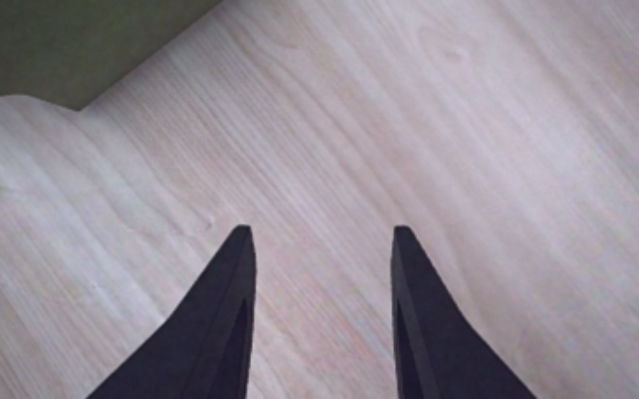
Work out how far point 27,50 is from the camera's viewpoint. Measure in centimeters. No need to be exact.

23 centimeters.

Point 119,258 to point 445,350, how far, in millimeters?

247 millimeters.

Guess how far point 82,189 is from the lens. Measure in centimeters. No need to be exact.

30 centimeters.

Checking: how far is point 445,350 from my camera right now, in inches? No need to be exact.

3 inches.

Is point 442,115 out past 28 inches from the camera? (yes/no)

No.

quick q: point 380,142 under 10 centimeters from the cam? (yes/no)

No.

